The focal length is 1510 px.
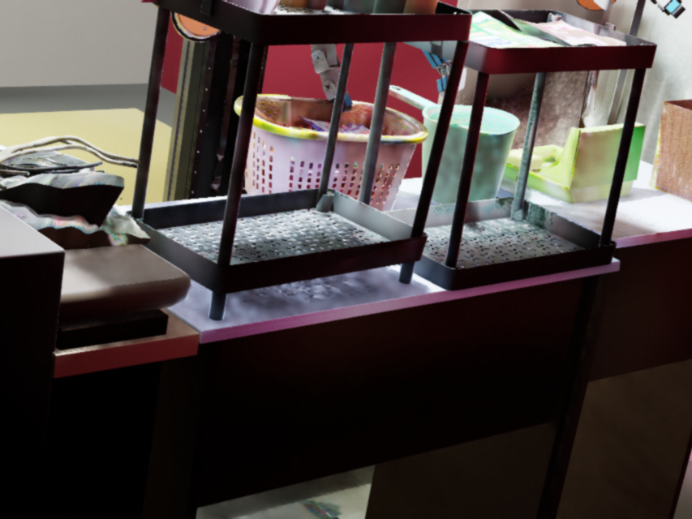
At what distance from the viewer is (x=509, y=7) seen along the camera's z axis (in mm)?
3732

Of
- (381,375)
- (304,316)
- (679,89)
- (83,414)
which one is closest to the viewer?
(83,414)

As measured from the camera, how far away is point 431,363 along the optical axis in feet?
6.678

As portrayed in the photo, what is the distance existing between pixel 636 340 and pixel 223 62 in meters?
0.948

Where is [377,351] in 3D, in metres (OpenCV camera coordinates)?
(0.041, 0.119, 1.958)

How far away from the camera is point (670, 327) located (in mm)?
2464

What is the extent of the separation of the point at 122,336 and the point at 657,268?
1038 mm

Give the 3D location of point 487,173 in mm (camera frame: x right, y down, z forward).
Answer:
(215, -131, 2284)

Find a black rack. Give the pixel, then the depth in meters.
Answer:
(225,230), 1.702 meters

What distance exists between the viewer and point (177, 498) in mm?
1836

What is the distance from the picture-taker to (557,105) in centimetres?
370.1

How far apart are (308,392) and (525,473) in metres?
0.547

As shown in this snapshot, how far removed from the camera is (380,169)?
2157 mm

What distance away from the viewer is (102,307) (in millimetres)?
1631

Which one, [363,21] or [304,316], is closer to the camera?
[363,21]

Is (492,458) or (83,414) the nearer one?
(83,414)

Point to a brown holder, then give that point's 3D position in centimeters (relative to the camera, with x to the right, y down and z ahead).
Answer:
(678, 167), at (54.8, -15.2, 248.3)

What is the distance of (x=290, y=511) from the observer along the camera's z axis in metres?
2.780

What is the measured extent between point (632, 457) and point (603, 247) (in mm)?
685
